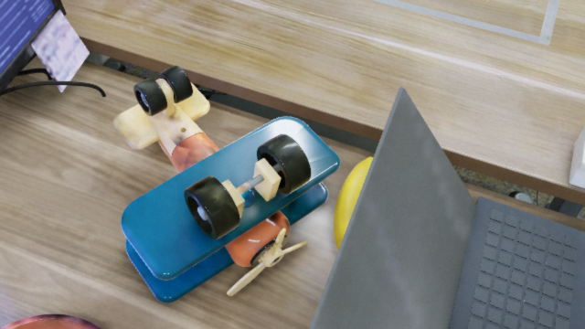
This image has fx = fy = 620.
Q: Ranking point (x=113, y=176) and the toy at (x=241, y=190) by distance from the camera, which comes out farther?
A: point (x=113, y=176)
Q: Find which of point (x=241, y=219) and point (x=519, y=119) lies farther from the camera.
A: point (x=519, y=119)
Q: Which is nearer to us in this shot, point (x=239, y=279) or point (x=154, y=18)?
A: point (x=239, y=279)
Q: Between point (x=579, y=190) and point (x=512, y=54), which is nearer the lens?
A: point (x=579, y=190)
